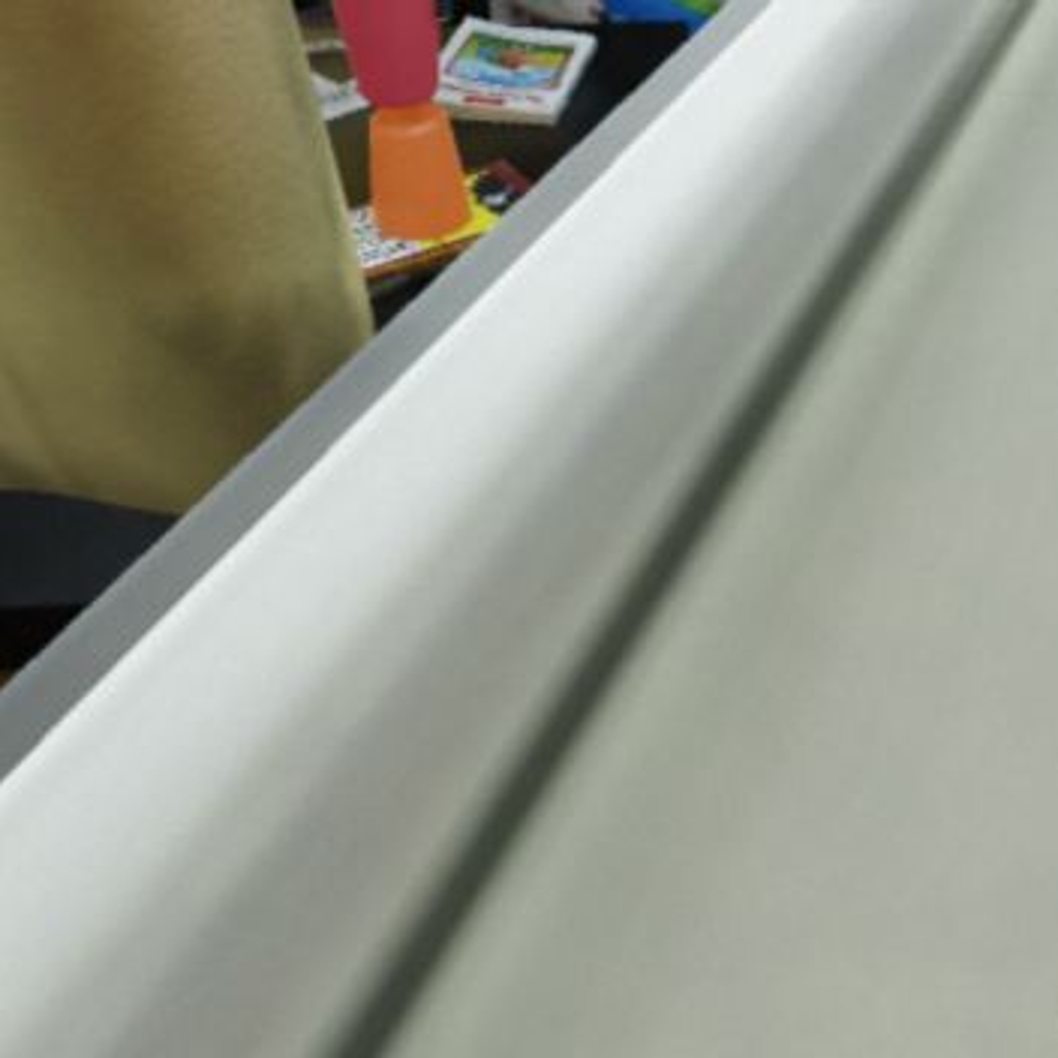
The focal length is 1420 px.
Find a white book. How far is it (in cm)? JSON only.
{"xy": [482, 52], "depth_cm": 138.0}
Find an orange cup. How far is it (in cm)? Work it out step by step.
Position in the image: (419, 151)
Edge pixels: (370, 175), (462, 169)
Apparent size = √((462 - 370)² + (175 - 169)²) = 92 px
True size ≈ 6.7 cm
Distance from the camera = focal length · true size / apparent size = 1420 · 6.7 / 92 = 103.4 cm
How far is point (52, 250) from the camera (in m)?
0.369
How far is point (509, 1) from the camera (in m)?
1.894
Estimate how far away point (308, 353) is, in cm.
40.6
